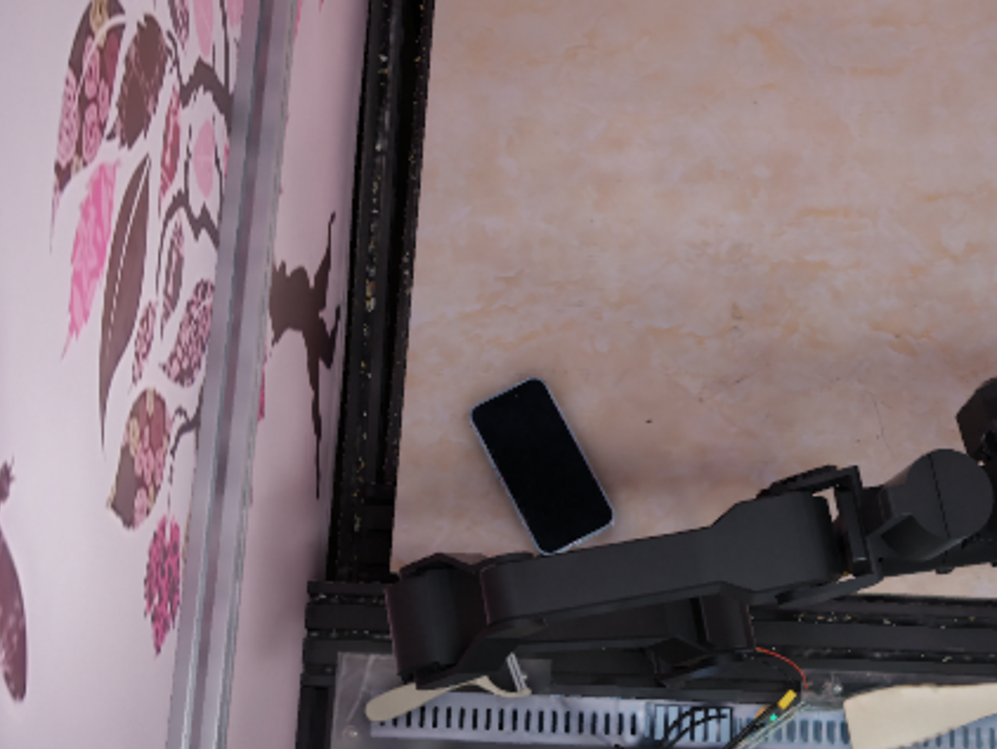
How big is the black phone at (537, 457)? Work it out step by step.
True span ≈ 14.5 cm
Edge pixels: (504, 392), (580, 538)
Apparent span = √((580 - 504)² + (538 - 392)²) = 165 px
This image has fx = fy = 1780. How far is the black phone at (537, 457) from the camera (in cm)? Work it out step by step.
Depth = focal length · true span / apparent span = 1780 · 14.5 / 165 = 156.4 cm
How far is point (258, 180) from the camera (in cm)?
113.2
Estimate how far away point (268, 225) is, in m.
1.128
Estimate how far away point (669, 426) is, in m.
1.551
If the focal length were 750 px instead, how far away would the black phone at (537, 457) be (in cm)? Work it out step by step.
Depth = focal length · true span / apparent span = 750 · 14.5 / 165 = 65.9 cm
